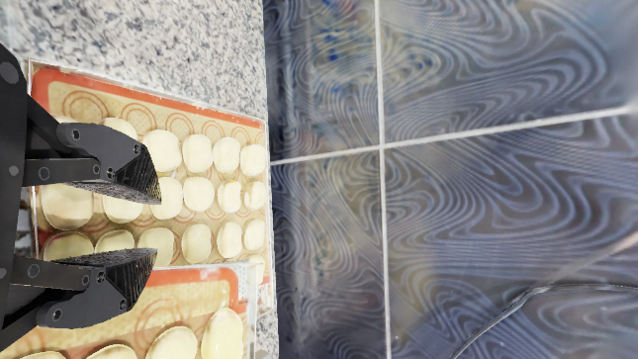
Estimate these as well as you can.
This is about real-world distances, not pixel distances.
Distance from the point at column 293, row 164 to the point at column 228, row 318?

34.7 centimetres

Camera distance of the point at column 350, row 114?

52.2 centimetres

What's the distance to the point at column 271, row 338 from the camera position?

52.3 centimetres

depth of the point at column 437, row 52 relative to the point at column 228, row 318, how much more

19.4 centimetres

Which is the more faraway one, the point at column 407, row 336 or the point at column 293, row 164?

The point at column 293, row 164

